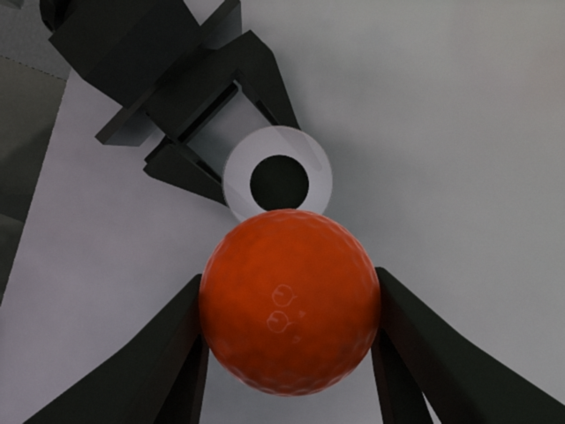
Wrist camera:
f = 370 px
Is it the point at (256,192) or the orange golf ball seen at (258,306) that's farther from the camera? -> the point at (256,192)
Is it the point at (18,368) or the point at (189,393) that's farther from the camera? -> the point at (18,368)
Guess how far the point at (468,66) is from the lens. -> 28.1cm
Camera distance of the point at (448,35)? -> 27.9cm
